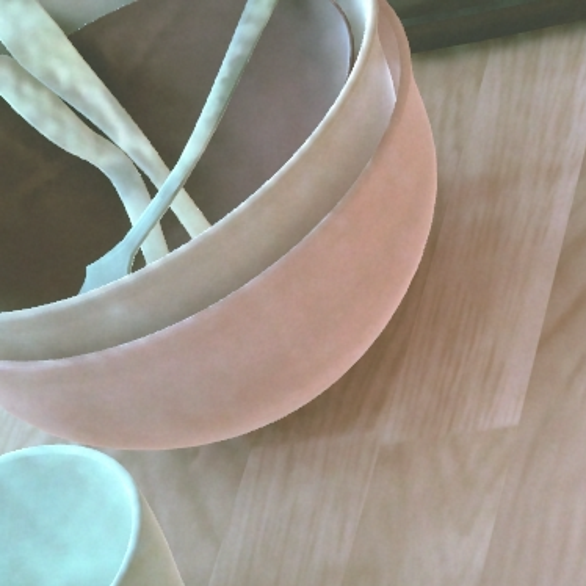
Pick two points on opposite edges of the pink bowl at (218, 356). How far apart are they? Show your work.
Physical span ≈ 15.1 cm
Edges: (91, 444), (429, 122)
Span in pixels = √((429 - 91)² + (444 - 122)²) = 467 px
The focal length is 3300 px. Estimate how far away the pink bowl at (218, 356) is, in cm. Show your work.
Distance from the camera = focal length · physical span / span in pixels = 3300 · 15.1 / 467 = 106.7 cm
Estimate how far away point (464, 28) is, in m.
1.21
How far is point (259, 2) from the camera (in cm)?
110.8
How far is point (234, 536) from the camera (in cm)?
108.4
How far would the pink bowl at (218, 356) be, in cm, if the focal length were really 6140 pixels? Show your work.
Distance from the camera = focal length · physical span / span in pixels = 6140 · 15.1 / 467 = 198.5 cm
